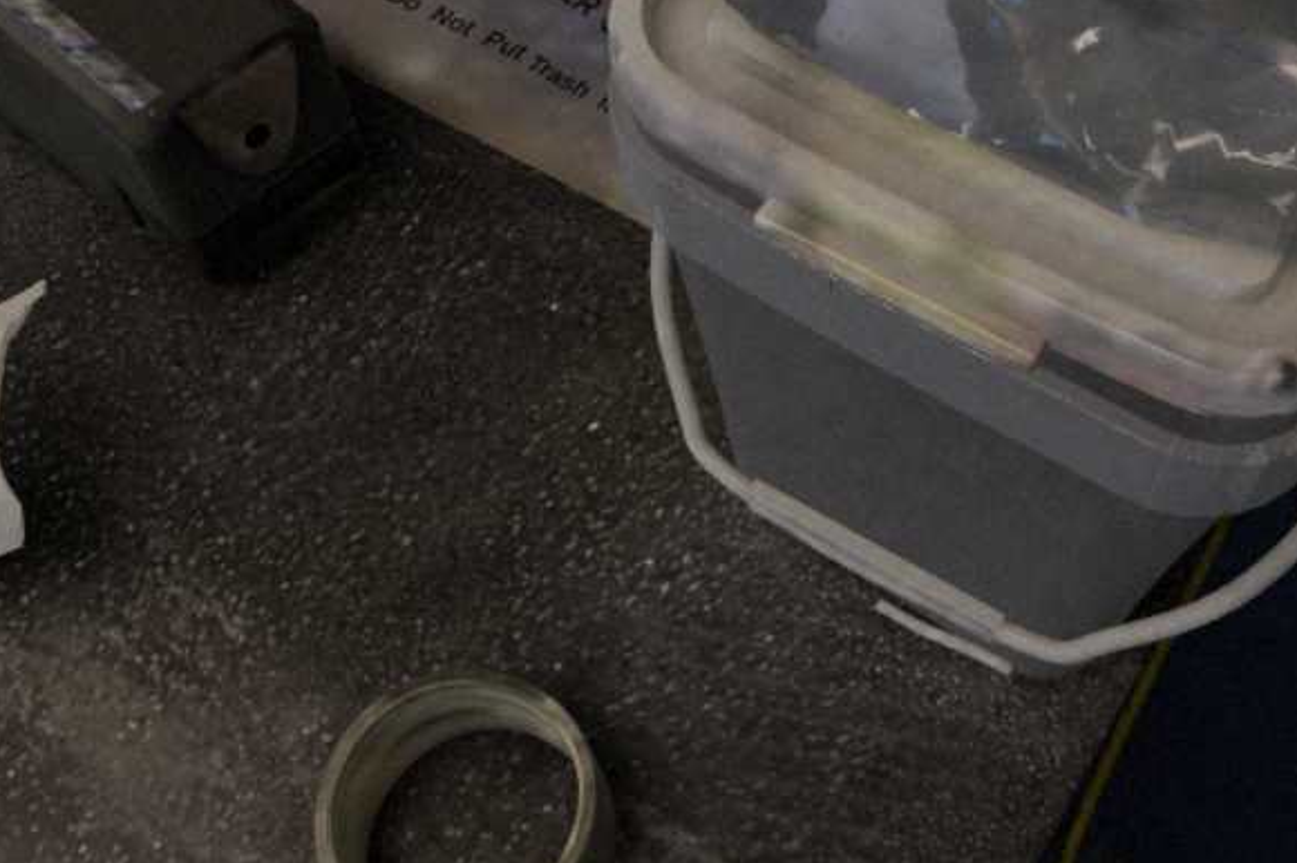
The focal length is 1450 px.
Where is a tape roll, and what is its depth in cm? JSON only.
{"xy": [363, 779], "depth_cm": 44.6}
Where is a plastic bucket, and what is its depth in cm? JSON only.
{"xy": [1047, 486], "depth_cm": 35.8}
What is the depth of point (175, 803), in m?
0.468
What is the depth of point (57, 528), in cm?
51.8
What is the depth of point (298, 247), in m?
0.589
